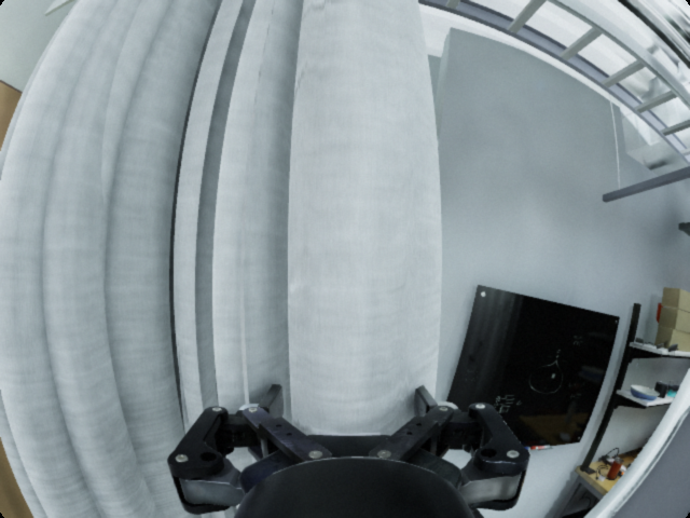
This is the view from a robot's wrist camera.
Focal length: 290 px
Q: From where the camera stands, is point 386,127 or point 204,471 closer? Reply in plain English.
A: Point 204,471 is nearer.
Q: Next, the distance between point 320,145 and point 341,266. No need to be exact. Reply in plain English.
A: 0.06 metres or so.
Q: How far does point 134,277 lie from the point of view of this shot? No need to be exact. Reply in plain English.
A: Around 0.17 metres.
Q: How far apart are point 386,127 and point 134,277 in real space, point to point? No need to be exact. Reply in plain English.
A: Best guess: 0.19 metres.
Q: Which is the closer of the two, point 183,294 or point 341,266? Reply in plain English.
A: Point 341,266, by the look of it.
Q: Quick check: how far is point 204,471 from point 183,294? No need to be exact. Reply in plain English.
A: Approximately 0.11 metres.
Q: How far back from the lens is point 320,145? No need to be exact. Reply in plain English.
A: It's roughly 0.14 metres from the lens.
